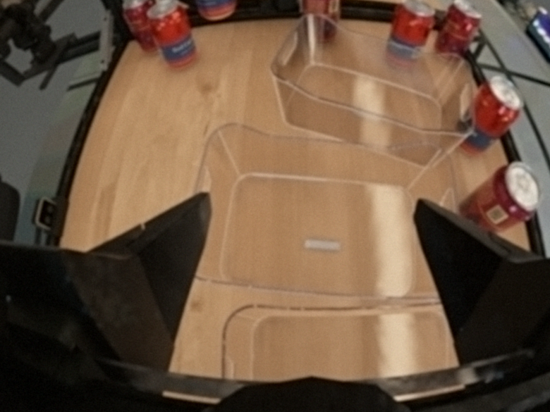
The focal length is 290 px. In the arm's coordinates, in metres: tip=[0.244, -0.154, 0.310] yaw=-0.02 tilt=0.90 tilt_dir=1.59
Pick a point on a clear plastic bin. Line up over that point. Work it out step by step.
Clear plastic bin: pixel (385, 92)
Where the gripper would land: (303, 280)
Gap right in the picture ≈ 0.130 m
Gap up in the picture ≈ 0.289 m
Picture right, in the arm's axes = (cos(yaw), sin(yaw)) = (cos(-0.02), sin(-0.02)) = (1.000, -0.020)
Picture up, in the arm's axes = (-sin(yaw), cos(yaw)) = (0.020, 1.000)
Move = gap right × picture right + gap up × picture up = 0.130 × (1.000, -0.020) + 0.289 × (0.020, 1.000) = (0.136, 0.286) m
New position = tip + move = (0.244, -0.154) + (0.136, 0.286) = (0.380, 0.132) m
Distance to move = √(0.136² + 0.286²) = 0.317 m
Lined up already (within 0.02 m)? 0.317 ≥ 0.02, so no
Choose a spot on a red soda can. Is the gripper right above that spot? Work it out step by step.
Red soda can: pixel (211, 0)
Where the gripper would land: (303, 280)
Gap right in the picture ≈ -0.145 m
Gap up in the picture ≈ 0.400 m
Picture right, in the arm's axes = (cos(yaw), sin(yaw)) = (cos(-0.02), sin(-0.02)) = (1.000, -0.020)
Picture up, in the arm's axes = (-sin(yaw), cos(yaw)) = (0.020, 1.000)
Move = gap right × picture right + gap up × picture up = -0.145 × (1.000, -0.020) + 0.400 × (0.020, 1.000) = (-0.137, 0.403) m
New position = tip + move = (0.244, -0.154) + (-0.137, 0.403) = (0.107, 0.249) m
Distance to move = √((-0.137)² + 0.403²) = 0.426 m
Lined up (within 0.02 m)? 0.426 ≥ 0.02, so no
